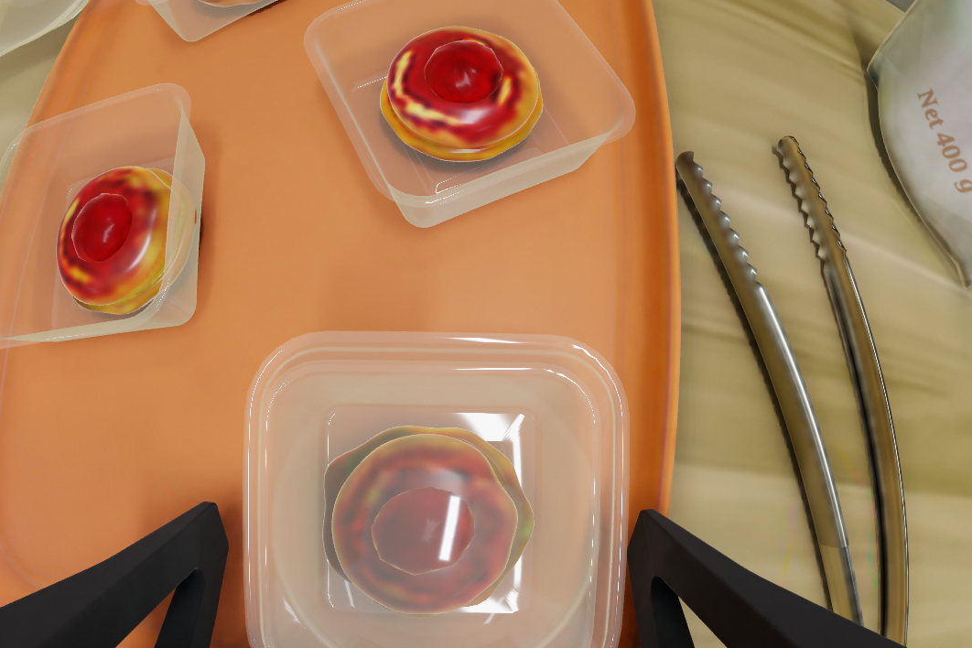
Is the gripper more to the left than the round red pastry at pixel (491, 80) is? yes
Based on this wrist cam shot, is point (758, 256) left of where the TCP is now? no
What's the approach-axis offset to the round red pastry at pixel (491, 80) from the fingertips? 63 mm
How far away from the viewer does point (758, 256) sit? 140 mm
How far left/right, up/down and in/out from the fingertips is point (742, 232)? 98 mm right, 53 mm up and 68 mm forward
